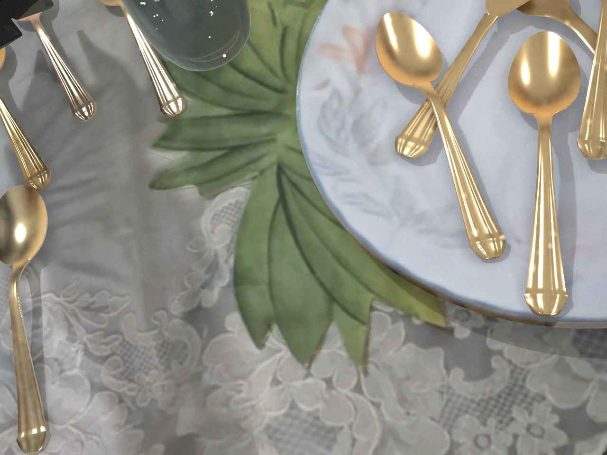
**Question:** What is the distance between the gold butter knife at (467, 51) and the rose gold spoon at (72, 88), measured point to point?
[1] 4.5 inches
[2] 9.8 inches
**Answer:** [2] 9.8 inches

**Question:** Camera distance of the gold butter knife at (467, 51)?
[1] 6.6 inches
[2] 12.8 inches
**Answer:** [2] 12.8 inches

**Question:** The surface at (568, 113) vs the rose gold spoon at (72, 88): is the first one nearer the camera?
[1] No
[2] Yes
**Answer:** [2] Yes

